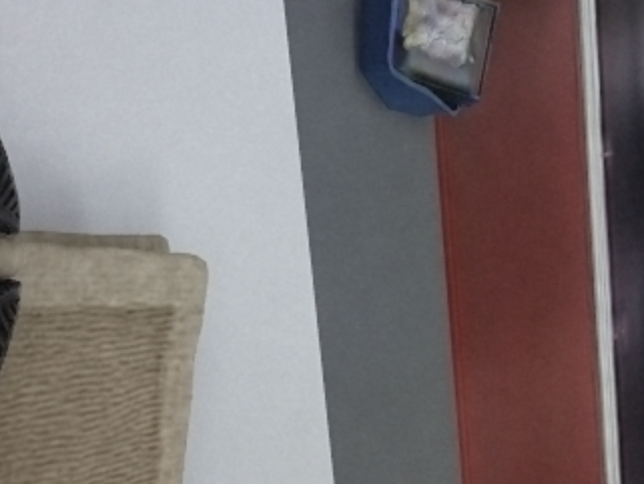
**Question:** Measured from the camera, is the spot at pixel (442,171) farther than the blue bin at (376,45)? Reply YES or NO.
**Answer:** YES

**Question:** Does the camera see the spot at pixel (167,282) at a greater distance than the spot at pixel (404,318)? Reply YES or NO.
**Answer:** NO

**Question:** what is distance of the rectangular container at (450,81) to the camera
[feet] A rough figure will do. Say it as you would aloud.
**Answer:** six feet

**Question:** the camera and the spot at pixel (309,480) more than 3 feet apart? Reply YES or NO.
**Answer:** NO

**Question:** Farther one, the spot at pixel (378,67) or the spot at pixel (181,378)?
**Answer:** the spot at pixel (378,67)

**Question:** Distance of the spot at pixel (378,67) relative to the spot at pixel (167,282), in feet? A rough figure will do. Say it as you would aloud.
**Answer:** five feet

